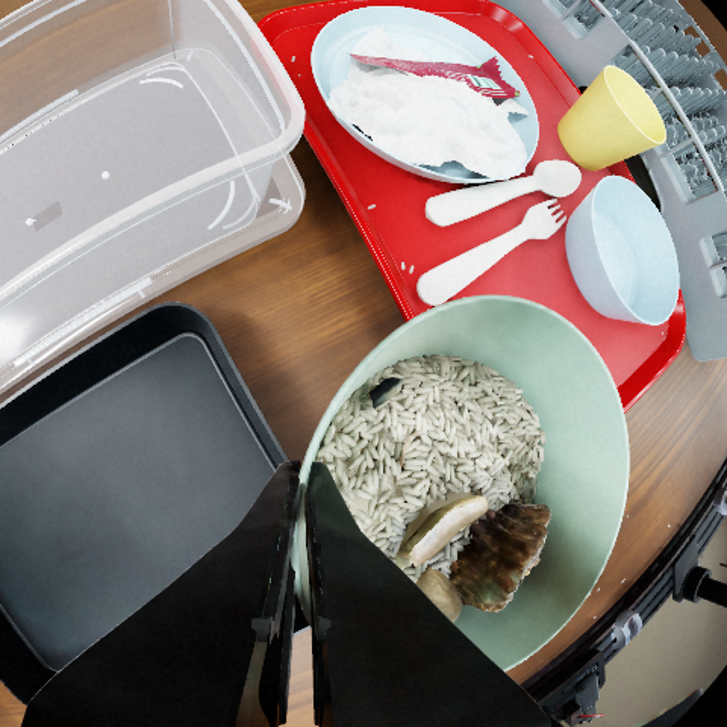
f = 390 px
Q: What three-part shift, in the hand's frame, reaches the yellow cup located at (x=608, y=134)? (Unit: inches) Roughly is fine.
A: right 9 inches, up 5 inches and forward 8 inches
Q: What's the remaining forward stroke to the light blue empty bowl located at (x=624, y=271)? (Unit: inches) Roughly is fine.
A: ~8 inches
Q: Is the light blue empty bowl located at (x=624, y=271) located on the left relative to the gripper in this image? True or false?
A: false
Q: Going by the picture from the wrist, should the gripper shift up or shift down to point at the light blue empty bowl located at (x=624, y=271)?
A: up
